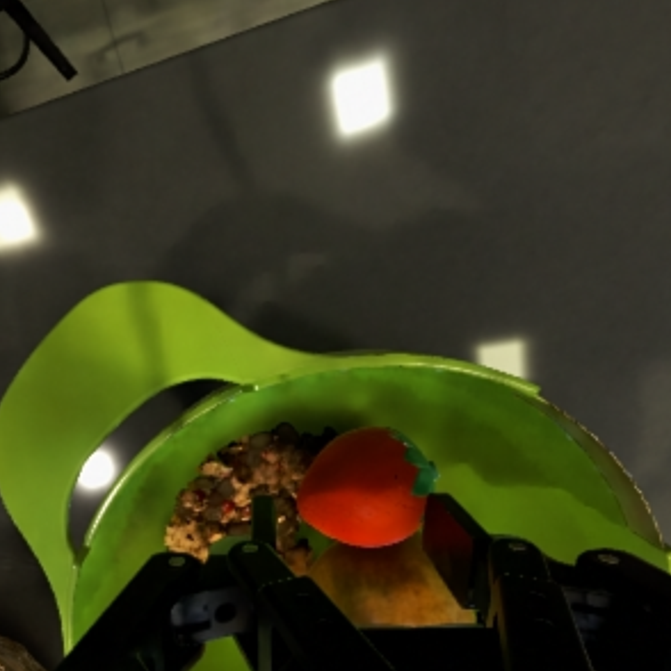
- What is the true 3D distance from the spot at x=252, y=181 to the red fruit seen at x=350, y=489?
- 12.2 centimeters
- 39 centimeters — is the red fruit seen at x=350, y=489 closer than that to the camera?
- Yes
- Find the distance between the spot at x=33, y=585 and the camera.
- 19.5 centimeters
